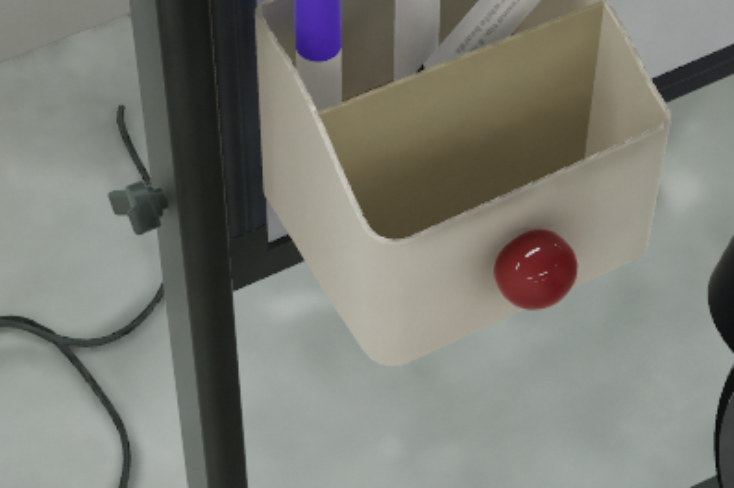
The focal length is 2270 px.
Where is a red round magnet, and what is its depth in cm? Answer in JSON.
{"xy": [553, 270], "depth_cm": 81.4}
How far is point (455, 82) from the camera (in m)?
0.824
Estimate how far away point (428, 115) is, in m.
0.832
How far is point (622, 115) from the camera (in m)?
0.856
